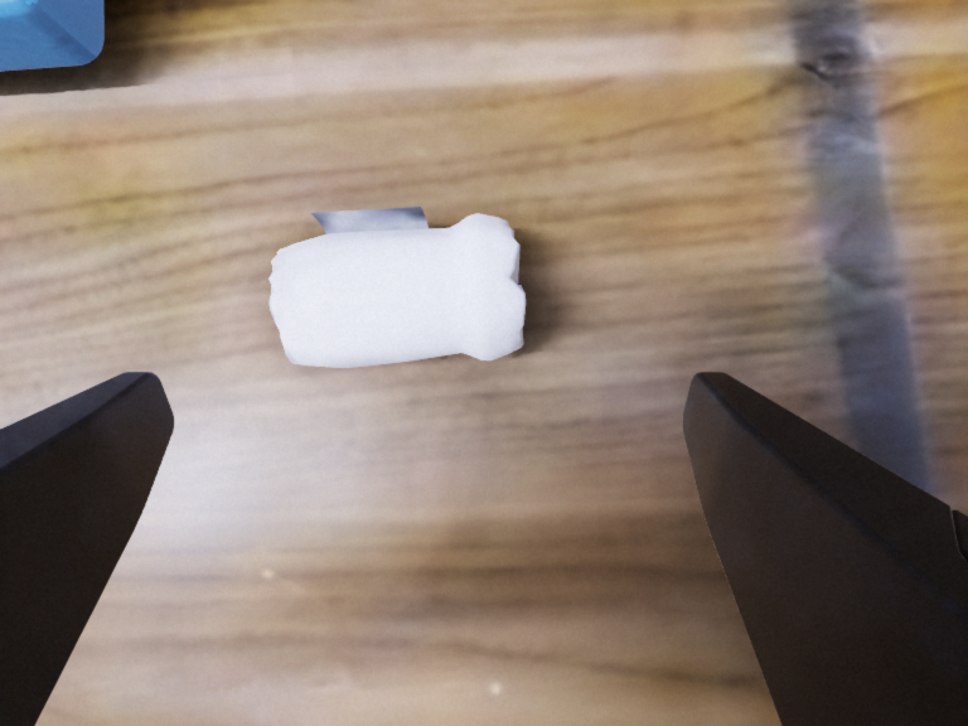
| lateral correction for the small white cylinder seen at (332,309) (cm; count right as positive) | -2.4 |
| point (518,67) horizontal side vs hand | right |
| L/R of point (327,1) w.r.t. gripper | left |
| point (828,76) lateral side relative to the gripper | right |
